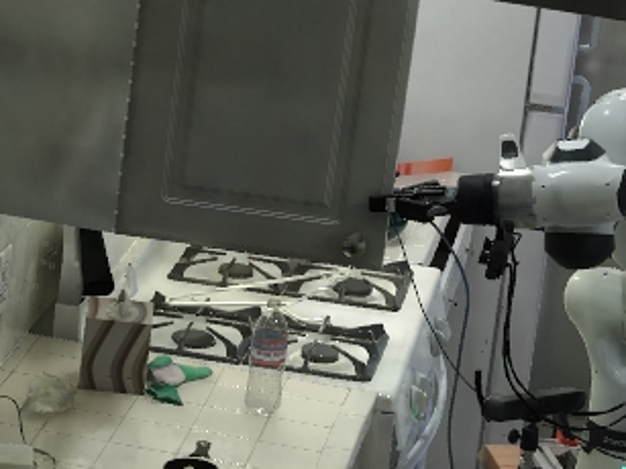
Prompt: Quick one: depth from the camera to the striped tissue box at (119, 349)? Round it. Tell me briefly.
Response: 402 cm.

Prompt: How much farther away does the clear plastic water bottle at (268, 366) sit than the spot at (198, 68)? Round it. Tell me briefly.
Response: Estimated 69 cm.

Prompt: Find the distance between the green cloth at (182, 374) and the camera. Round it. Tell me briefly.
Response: It's about 411 cm away.

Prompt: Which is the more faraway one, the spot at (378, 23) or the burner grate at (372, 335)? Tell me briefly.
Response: My answer is the burner grate at (372, 335).

